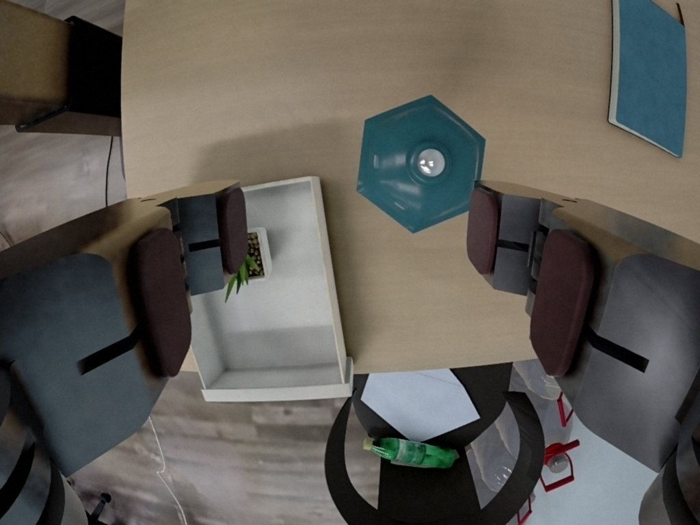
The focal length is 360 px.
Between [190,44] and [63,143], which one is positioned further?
[63,143]

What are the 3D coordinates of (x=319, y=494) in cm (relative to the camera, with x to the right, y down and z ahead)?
(-14.9, 113.3, 147.8)

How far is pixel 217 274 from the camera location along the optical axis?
114 mm

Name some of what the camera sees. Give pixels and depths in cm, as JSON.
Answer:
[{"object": "green plastic bottle", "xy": [426, 454], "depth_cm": 86.6}, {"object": "blue notebook", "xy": [647, 36], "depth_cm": 28.3}, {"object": "teal lamp", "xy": [427, 154], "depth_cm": 18.2}]

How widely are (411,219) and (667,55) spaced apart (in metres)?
0.481

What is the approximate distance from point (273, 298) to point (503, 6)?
17.21 inches

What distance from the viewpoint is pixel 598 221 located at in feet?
0.202

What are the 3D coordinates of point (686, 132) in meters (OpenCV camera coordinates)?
(0.488, -0.189, 0.325)

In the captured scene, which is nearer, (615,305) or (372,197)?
(615,305)

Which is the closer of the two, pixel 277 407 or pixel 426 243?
pixel 426 243

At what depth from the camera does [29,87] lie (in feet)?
0.823

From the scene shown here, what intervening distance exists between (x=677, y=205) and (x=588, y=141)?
0.644ft

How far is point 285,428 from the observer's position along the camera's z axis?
4.493 feet

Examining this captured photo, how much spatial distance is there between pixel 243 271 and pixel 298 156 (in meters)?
0.137

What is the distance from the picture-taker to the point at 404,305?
1.325ft

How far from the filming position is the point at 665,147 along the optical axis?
1.060 ft

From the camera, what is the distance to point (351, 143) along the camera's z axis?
360mm

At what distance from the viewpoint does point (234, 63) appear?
34.0cm
